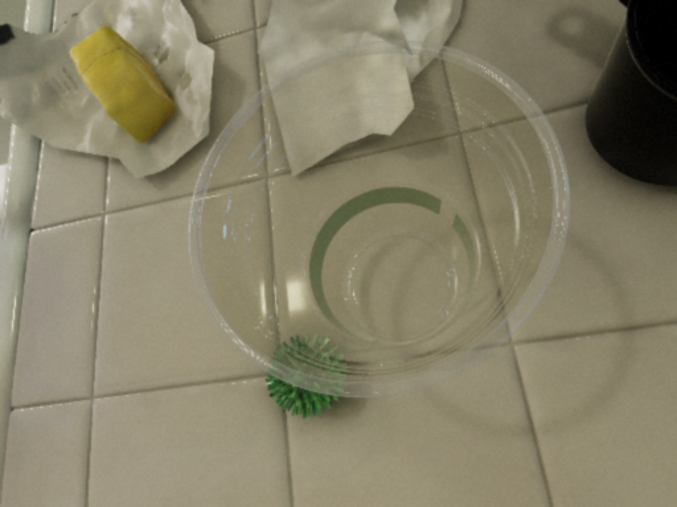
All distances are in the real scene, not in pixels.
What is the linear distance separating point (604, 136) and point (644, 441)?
13.0 cm

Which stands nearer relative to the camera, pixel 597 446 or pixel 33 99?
pixel 597 446

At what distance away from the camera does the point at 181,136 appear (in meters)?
0.250

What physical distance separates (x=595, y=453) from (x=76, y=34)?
1.359ft

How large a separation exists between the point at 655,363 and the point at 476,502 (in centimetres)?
9.5

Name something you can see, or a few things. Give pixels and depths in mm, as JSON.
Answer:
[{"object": "yellow butter", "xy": [148, 101], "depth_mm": 244}, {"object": "clear cup", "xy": [287, 248], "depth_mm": 153}]

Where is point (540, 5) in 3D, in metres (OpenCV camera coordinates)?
(0.112, -0.137, 0.224)

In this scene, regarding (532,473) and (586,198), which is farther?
(586,198)

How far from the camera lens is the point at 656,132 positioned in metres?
0.155

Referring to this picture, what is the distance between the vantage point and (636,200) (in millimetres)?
187

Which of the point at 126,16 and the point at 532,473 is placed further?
the point at 126,16

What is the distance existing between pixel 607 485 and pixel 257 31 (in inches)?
12.19

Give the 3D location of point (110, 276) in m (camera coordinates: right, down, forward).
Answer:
(-0.138, 0.014, 0.244)

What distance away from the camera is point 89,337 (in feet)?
0.775

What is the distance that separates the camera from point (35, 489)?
0.219 m

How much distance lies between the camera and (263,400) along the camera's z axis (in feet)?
0.665

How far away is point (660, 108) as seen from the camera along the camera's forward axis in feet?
0.476

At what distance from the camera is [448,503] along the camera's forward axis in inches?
6.81
